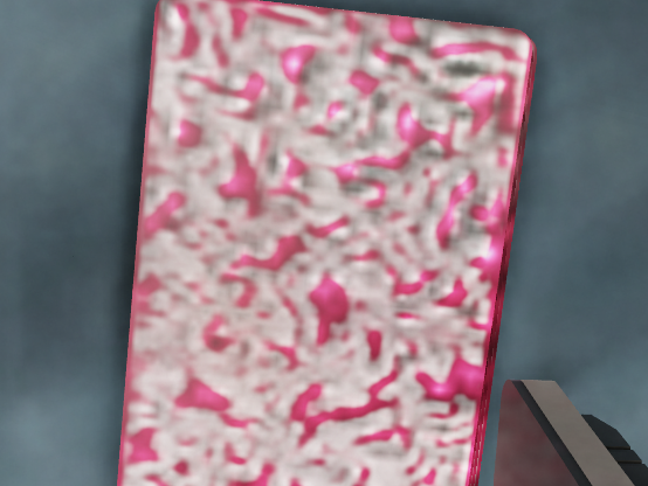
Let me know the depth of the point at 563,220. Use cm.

16.7 centimetres

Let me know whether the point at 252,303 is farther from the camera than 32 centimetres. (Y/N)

N

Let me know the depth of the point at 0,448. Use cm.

17.1 centimetres

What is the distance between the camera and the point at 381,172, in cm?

15.8 centimetres

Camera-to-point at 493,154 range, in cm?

15.8 centimetres

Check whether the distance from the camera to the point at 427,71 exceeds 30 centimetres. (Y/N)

N

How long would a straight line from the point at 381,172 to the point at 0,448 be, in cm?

8.0 centimetres

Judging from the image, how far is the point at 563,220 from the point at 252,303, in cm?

5.3 centimetres

